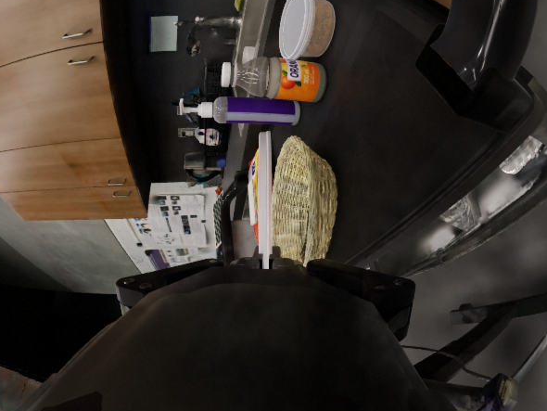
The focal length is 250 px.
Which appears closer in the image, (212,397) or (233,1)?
(212,397)

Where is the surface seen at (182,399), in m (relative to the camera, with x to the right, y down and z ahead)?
(-0.007, 0.015, 0.014)

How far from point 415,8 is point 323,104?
0.205 meters

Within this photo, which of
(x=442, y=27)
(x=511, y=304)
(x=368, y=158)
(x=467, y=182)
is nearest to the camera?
(x=442, y=27)

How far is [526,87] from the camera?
8.3 centimetres

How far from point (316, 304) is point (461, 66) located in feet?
0.372

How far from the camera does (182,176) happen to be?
1688 mm

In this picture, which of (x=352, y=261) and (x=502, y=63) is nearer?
(x=502, y=63)

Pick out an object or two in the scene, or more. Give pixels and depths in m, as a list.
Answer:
- clear plastic tub [317,39]: 0.288 m
- purple bottle [232,106]: 0.389 m
- cabinet door [33,91]: 0.609 m
- wicker basket [324,175]: 0.299 m
- lid [267,192]: 0.147 m

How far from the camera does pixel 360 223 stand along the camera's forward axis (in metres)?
0.279

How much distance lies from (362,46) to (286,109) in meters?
0.196

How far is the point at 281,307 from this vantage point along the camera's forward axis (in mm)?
30

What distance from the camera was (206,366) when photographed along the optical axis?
1.8cm

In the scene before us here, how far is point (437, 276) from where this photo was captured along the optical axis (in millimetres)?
975

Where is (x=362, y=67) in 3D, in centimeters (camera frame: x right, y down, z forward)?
(10.1, -15.7, 24.4)

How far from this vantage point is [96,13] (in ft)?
1.632

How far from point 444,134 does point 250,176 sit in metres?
0.526

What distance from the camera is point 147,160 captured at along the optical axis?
148.7 cm
